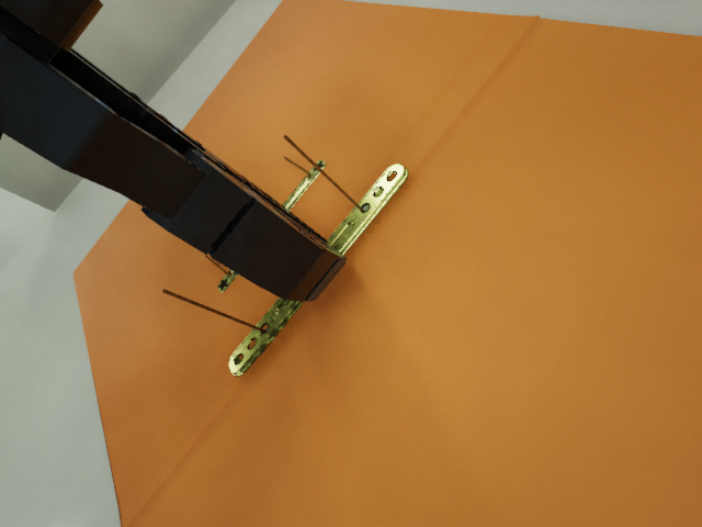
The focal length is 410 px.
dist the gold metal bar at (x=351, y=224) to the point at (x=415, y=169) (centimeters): 4.3
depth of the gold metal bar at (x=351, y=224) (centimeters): 20.9
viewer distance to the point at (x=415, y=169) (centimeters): 20.7
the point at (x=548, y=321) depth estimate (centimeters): 14.4
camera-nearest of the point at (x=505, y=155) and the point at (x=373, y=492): point at (x=373, y=492)
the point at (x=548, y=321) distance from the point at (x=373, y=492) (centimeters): 9.0
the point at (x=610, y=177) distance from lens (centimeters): 15.2
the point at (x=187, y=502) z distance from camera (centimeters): 20.1
